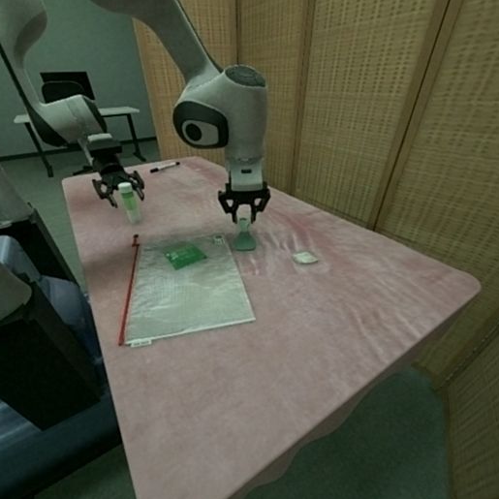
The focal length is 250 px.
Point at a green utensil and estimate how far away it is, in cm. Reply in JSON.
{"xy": [245, 244], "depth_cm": 66.4}
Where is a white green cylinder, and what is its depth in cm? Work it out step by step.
Pixel: (130, 207)
Endpoints: (123, 183), (137, 222)
Apparent size = √((137 - 123)² + (222 - 183)²) = 41 px
Actual size ≈ 11.7 cm
Depth = focal length × actual size / apparent size = 250 × 11.7 / 41 = 71.3 cm
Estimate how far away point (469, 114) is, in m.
0.689
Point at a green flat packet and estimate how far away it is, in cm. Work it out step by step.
Pixel: (174, 256)
Endpoints: (169, 261), (199, 249)
Apparent size = √((199 - 169)² + (261 - 249)²) = 32 px
Actual size ≈ 8.5 cm
Depth = focal length × actual size / apparent size = 250 × 8.5 / 32 = 66.4 cm
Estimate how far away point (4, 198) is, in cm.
75.9
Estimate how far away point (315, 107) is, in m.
1.057
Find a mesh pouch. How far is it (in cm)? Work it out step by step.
Pixel: (192, 287)
Endpoints: (128, 292), (236, 268)
Apparent size = √((236 - 128)² + (292 - 268)²) = 111 px
Actual size ≈ 24.1 cm
Depth = focal length × actual size / apparent size = 250 × 24.1 / 111 = 54.3 cm
